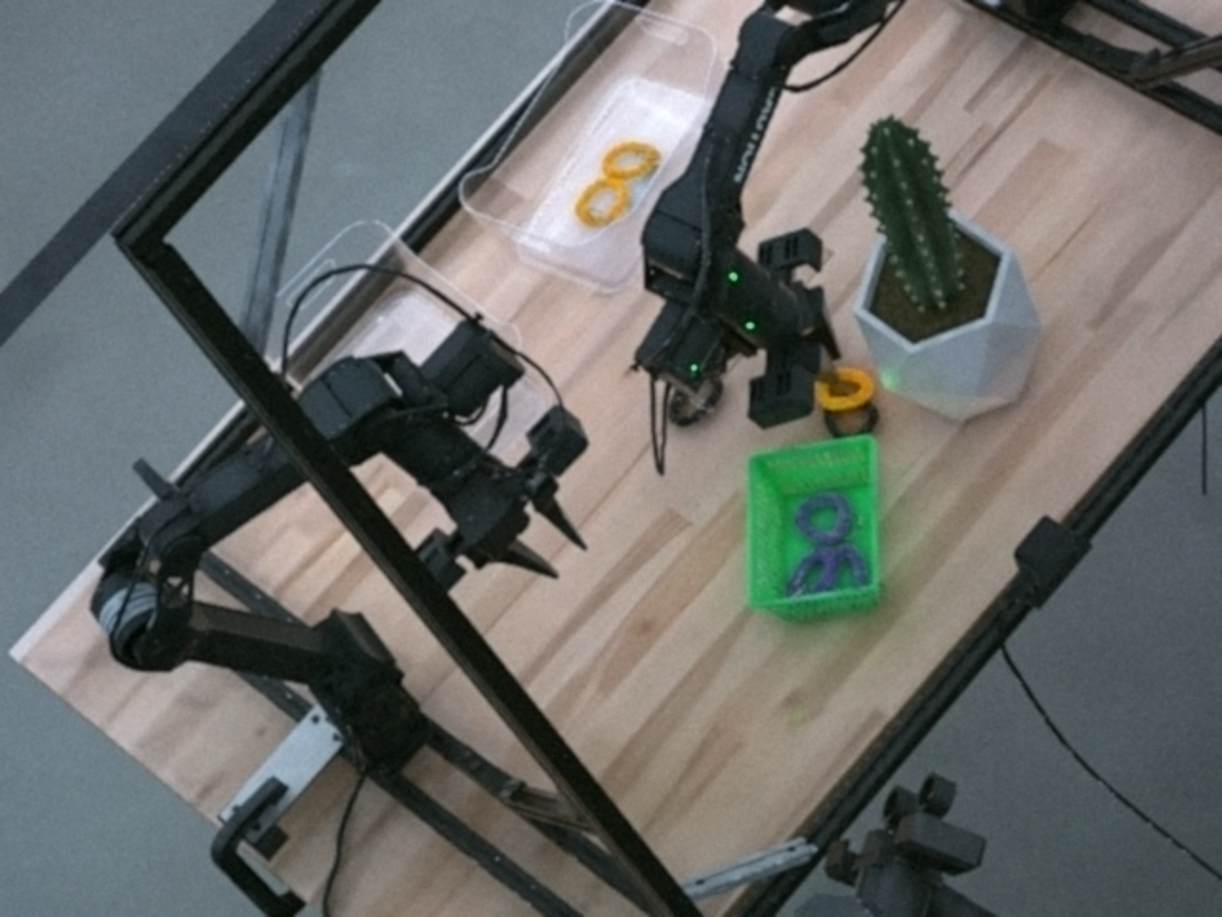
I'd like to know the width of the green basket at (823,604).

Probably around 0.12 m.

